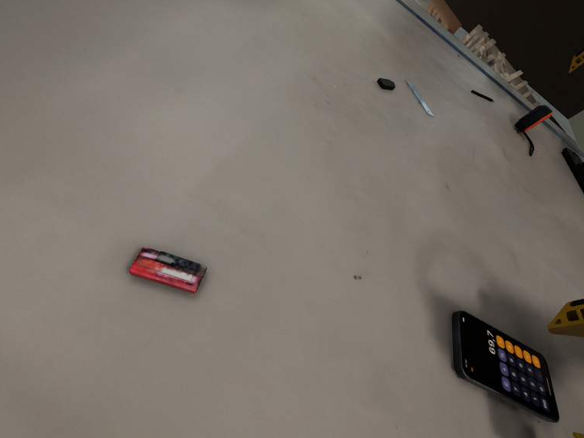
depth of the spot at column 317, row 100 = 41 centimeters.
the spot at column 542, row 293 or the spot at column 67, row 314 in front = The spot at column 67, row 314.
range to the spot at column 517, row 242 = 46 centimeters.
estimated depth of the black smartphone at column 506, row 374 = 29 centimeters.
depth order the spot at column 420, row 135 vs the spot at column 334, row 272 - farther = The spot at column 420, row 135.
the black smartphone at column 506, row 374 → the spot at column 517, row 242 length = 27 centimeters.
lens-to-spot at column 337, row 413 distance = 22 centimeters.
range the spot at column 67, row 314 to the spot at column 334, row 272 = 22 centimeters.
